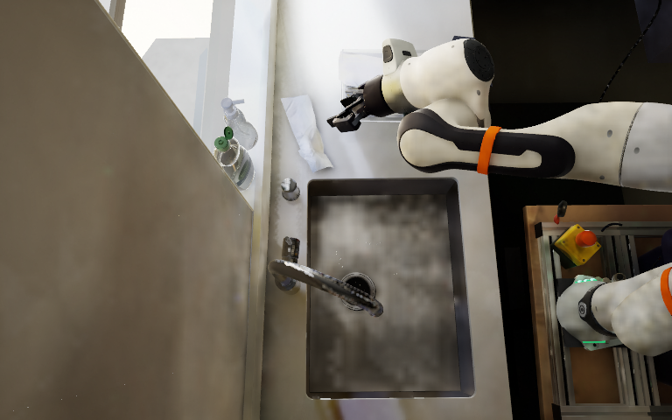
The z-distance from the camera to the crumpled white paper at pixel (305, 118) is 123 cm.
In the comparison between the faucet spout at pixel (283, 274) and the stop button at pixel (582, 243), the closer to the camera is the faucet spout.
Judging by eye, the surface at (189, 149) is 64 cm from the camera.
Depth comparison of the surface at (190, 285) and the surface at (459, 338): the farther is the surface at (459, 338).
As the crow flies, the faucet spout at pixel (283, 274) to the stop button at pixel (582, 243) is 76 cm.
The surface at (459, 338) lies at a distance from the crumpled white paper at pixel (305, 118) of about 74 cm.
Seen from the camera, the surface at (479, 370) lies at a depth of 107 cm.
Between the surface at (420, 361) and the surface at (274, 389), the object deeper in the scene is the surface at (420, 361).
